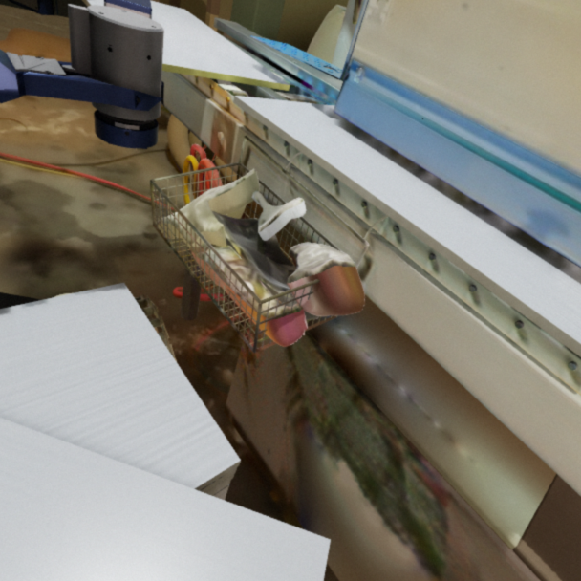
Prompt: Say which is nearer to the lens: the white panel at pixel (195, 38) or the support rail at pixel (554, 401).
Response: It looks like the support rail is nearer.

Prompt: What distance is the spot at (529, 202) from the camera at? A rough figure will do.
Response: It's roughly 38 centimetres from the lens.

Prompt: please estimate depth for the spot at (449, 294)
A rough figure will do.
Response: Its depth is about 36 centimetres.

